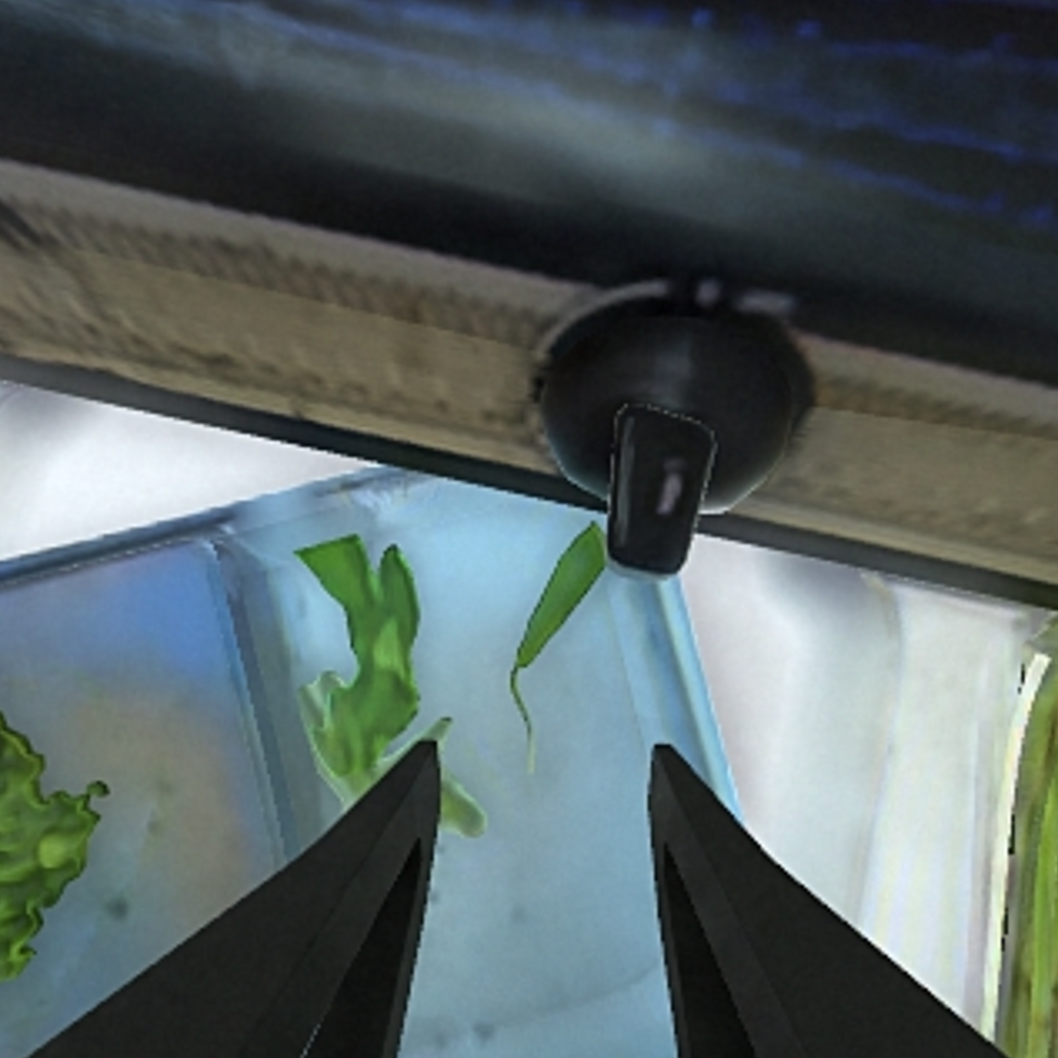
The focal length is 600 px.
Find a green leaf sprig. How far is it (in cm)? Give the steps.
Position in the image: (378, 655)
Endpoints: (353, 534), (373, 767)
Size in the image = √((373 - 353)² + (767 - 534)²) = 234 px
True size ≈ 7.1 cm
Distance from the camera = focal length × true size / size in the image = 600 × 7.1 / 234 = 18.2 cm
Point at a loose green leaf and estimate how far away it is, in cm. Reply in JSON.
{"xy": [559, 589], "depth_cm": 18.3}
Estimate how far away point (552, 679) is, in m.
0.19
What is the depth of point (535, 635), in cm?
18.2
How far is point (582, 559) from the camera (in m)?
0.18
